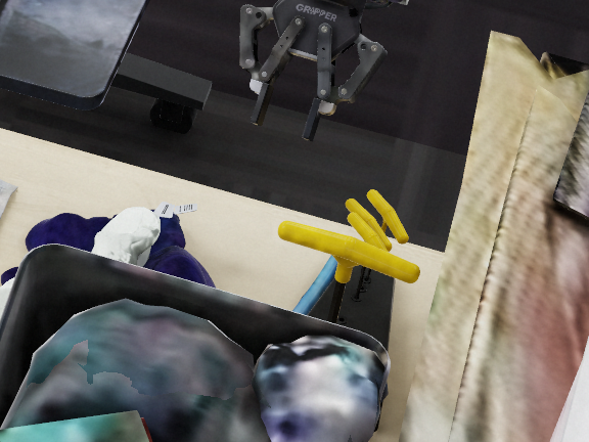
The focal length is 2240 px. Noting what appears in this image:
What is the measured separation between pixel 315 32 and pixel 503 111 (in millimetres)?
199

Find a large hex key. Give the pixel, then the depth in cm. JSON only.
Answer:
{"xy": [346, 252], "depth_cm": 197.6}

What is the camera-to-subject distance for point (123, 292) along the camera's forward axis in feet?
5.950

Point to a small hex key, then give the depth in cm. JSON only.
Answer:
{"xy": [381, 205], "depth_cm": 215.8}

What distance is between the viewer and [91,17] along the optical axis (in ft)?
8.203

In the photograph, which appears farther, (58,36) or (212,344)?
(58,36)

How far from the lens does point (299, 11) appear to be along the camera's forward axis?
6.703 ft

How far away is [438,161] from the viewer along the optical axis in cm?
367.3

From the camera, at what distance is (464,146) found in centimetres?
370.8

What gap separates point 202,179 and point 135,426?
1922 mm

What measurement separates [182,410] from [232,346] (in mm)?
85

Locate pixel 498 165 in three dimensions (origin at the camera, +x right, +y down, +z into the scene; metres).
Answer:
(0.173, -0.047, 1.901)

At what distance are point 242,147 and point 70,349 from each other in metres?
1.920

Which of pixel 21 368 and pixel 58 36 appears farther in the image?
pixel 58 36

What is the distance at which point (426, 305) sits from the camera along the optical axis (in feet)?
7.312

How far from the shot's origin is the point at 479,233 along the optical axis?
1837 millimetres

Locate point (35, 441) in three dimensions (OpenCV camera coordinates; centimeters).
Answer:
(-18.8, 16.0, 162.2)

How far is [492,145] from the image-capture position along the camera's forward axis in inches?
75.48

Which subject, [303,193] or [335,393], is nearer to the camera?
[335,393]
